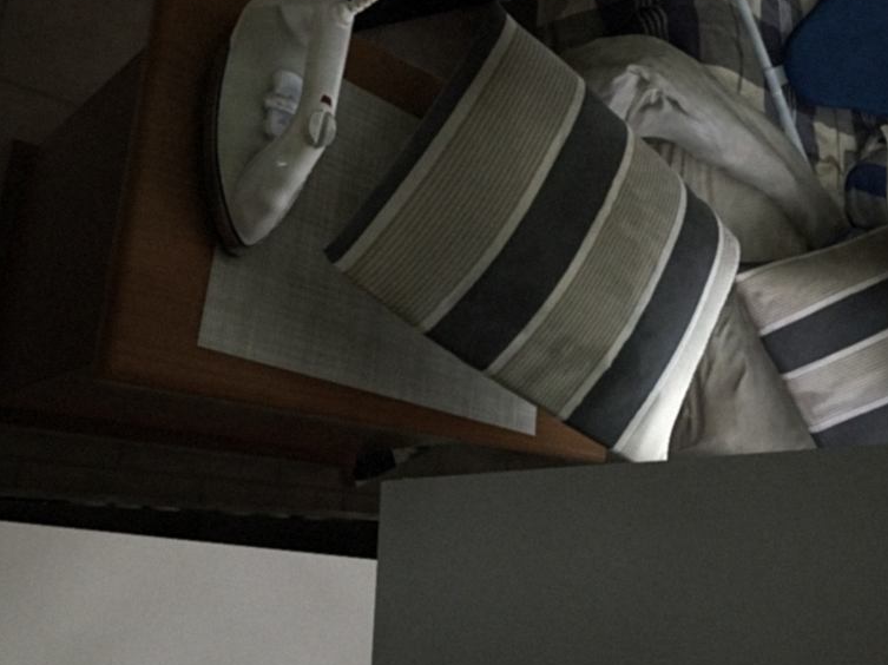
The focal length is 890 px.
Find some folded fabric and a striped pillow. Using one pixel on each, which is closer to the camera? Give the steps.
Folded fabric: at (665, 96), depth: about 138.5 cm
Striped pillow: at (554, 255), depth: about 85.9 cm
Compare the depths: 85.9 < 138.5
Closer to the camera: striped pillow
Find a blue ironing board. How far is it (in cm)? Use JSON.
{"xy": [853, 53], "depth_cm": 178.1}
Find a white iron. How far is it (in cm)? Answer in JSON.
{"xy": [260, 176], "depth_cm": 78.3}
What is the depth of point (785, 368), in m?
1.307
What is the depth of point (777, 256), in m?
1.496
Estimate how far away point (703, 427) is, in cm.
135.6
